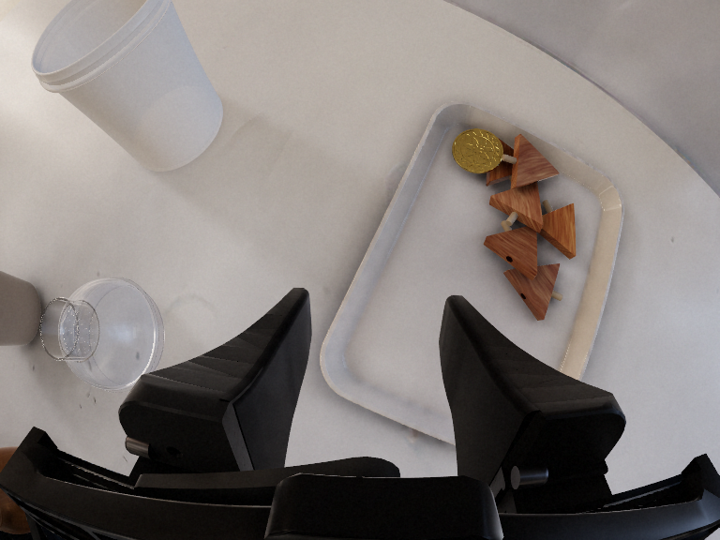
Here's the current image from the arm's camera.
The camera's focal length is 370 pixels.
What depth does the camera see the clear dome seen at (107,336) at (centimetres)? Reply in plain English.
Maybe 18.9cm.
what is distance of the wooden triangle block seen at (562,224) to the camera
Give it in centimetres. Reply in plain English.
It's roughly 24.2cm from the lens.
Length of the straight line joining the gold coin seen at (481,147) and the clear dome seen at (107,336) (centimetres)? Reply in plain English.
Estimated: 29.1cm.
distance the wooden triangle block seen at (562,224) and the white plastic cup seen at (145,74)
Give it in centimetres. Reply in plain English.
approx 29.9cm
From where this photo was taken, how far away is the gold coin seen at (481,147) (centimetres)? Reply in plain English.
Roughly 25.5cm.
